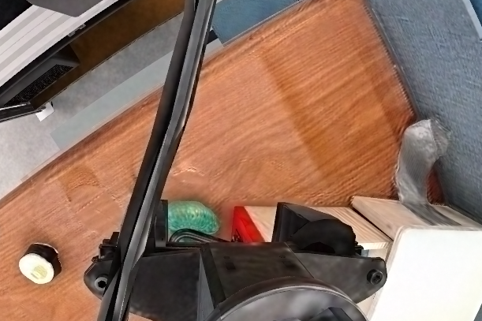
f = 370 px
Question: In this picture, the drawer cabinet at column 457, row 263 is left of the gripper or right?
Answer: right

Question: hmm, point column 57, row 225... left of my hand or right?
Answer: left

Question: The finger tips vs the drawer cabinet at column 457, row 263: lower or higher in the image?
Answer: higher

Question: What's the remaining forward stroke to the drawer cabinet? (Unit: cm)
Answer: ~7.3 cm

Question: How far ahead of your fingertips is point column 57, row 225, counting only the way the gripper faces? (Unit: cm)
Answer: ~14.5 cm

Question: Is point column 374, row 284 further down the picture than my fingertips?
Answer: yes

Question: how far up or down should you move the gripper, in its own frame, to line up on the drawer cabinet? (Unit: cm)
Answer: down 7.1 cm

